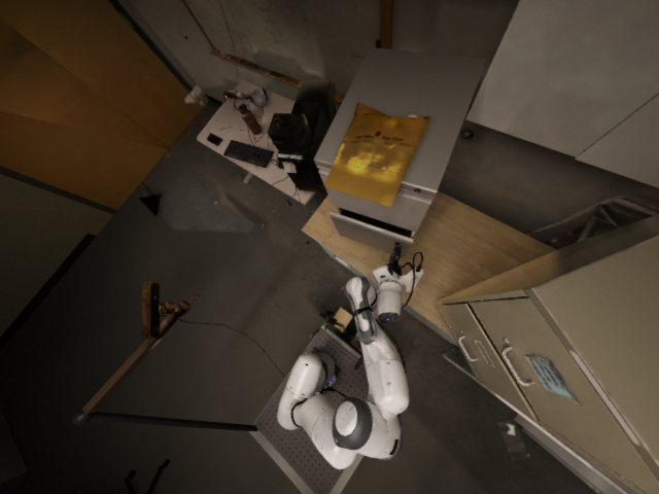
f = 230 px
The yellow padded envelope seen at [360, 172] and the keyboard seen at [240, 150]: which one is nearer to the camera?
Answer:
The yellow padded envelope.
The surface at [420, 436] and the black box seen at [284, 127]: which one is nearer to the camera?
Answer:
The black box seen at [284, 127].
The surface at [616, 169] and the surface at [261, 1]: which one is nearer to the camera?
Answer:
The surface at [616, 169].
